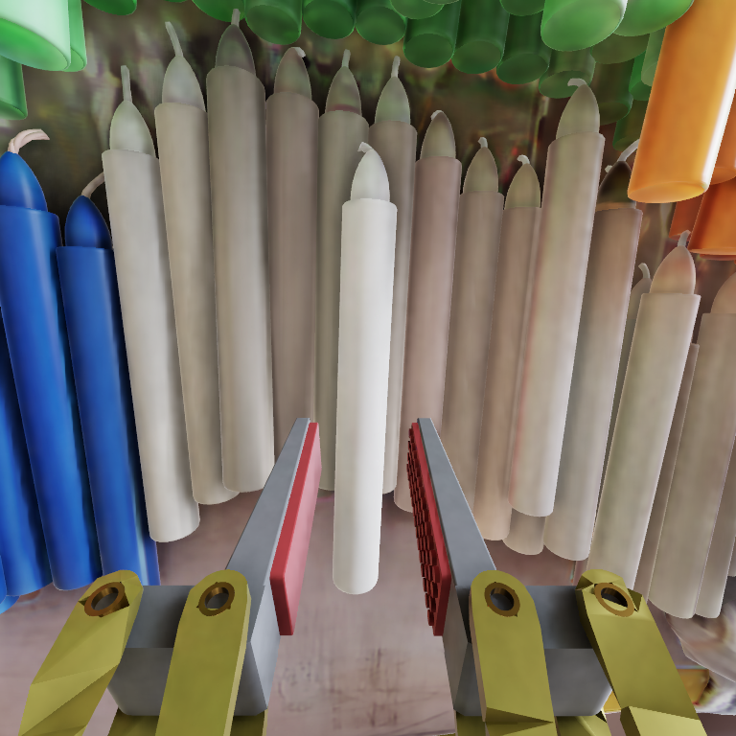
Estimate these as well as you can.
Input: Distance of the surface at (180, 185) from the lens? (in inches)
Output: 5.9 in
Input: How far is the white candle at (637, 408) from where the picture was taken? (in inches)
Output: 7.1 in
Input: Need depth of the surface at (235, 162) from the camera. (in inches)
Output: 5.8 in
